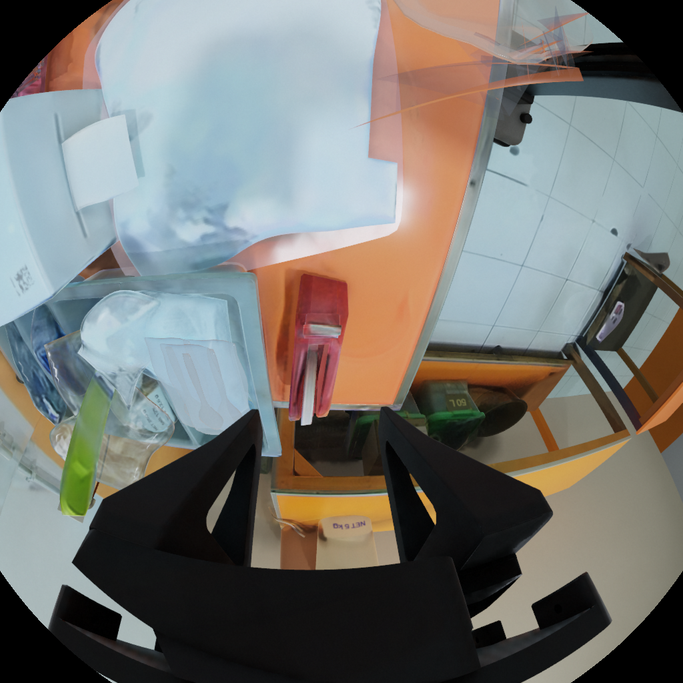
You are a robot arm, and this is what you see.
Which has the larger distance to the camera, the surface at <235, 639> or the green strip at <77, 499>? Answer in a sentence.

Between the surface at <235, 639> and the green strip at <77, 499>, the object deeper in the scene is the green strip at <77, 499>.

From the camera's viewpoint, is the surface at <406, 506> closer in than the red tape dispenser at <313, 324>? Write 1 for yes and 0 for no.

1

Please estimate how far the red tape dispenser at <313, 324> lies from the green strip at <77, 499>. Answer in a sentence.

A string stretched from the red tape dispenser at <313, 324> to the green strip at <77, 499> would measure 266mm.

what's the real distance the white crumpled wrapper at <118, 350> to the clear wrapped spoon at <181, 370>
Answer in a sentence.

Measured in 3D, the distance from the white crumpled wrapper at <118, 350> to the clear wrapped spoon at <181, 370> is 59mm.

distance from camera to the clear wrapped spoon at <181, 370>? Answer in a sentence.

The camera sees the clear wrapped spoon at <181, 370> at a depth of 194mm.

